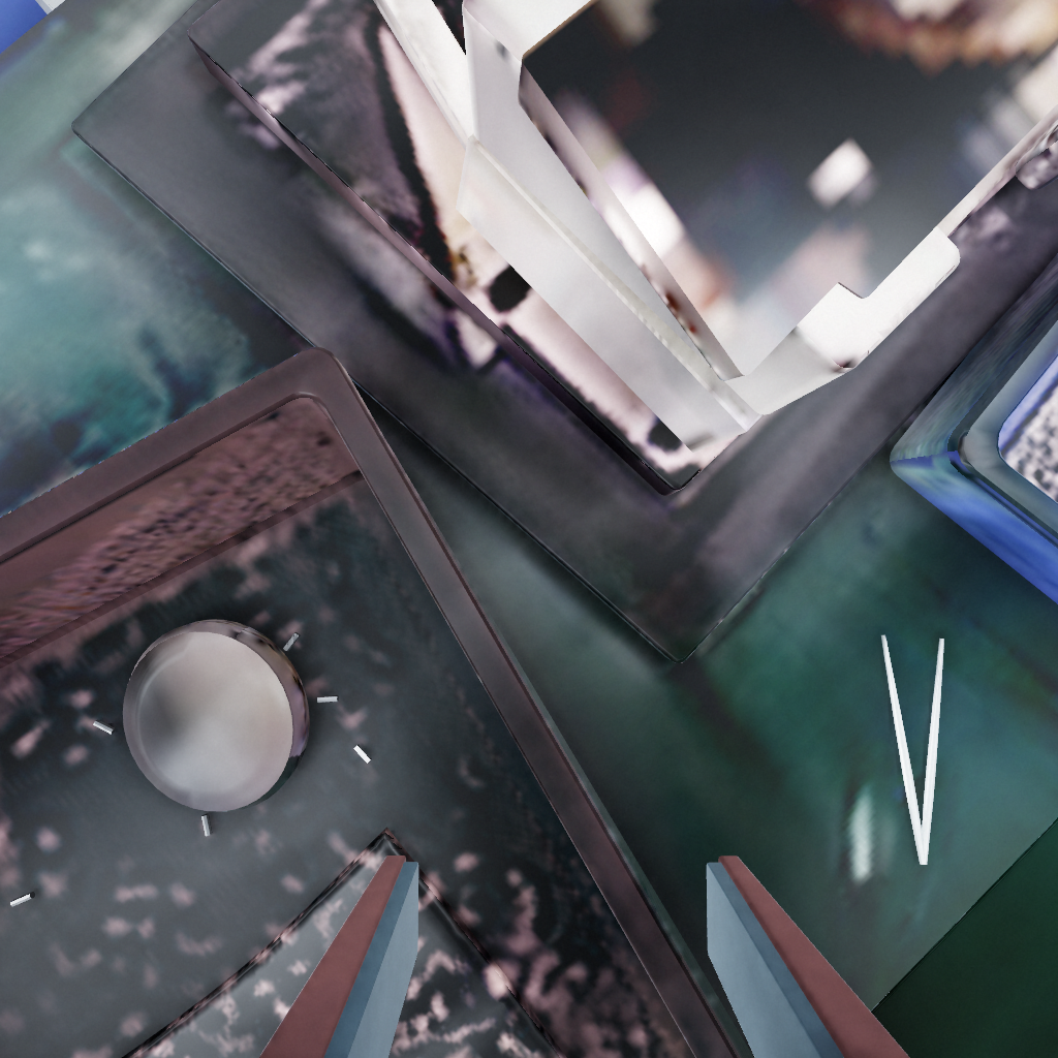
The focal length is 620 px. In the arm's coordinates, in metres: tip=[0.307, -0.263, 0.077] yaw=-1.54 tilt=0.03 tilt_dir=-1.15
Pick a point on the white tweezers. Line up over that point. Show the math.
White tweezers: at (923, 853)
Where the gripper would land: (548, 802)
Gap right in the image ≈ 0.118 m
Gap up in the image ≈ -0.019 m
Image right, in the arm's axes = (cos(yaw), sin(yaw)) = (cos(-1.54), sin(-1.54)) = (0.031, -1.000)
Image up, in the arm's axes = (-sin(yaw), cos(yaw)) = (1.000, 0.031)
Move = gap right × image right + gap up × image up = 0.118 × (0.031, -1.000) + (-0.019) × (1.000, 0.031) = (-0.015, -0.119) m
Target = tip + move = (0.307, -0.263) + (-0.015, -0.119) = (0.292, -0.382) m
Length of the move = √((-0.015)² + (-0.119)²) = 0.120 m
Lined up to begin with (within 0.02 m)? 0.120 ≥ 0.02, so no
